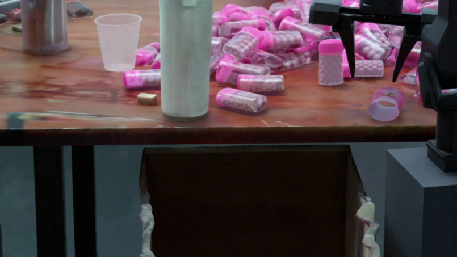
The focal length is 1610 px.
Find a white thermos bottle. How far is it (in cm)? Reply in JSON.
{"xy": [193, 3], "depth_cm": 206.5}
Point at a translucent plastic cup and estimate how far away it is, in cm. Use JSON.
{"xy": [125, 33], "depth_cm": 231.4}
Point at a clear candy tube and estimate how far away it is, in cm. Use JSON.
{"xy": [331, 62], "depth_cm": 226.9}
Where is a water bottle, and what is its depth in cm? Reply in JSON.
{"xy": [37, 19], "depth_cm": 241.0}
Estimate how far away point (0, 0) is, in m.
2.637
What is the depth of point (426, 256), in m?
1.918
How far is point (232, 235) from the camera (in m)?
2.323
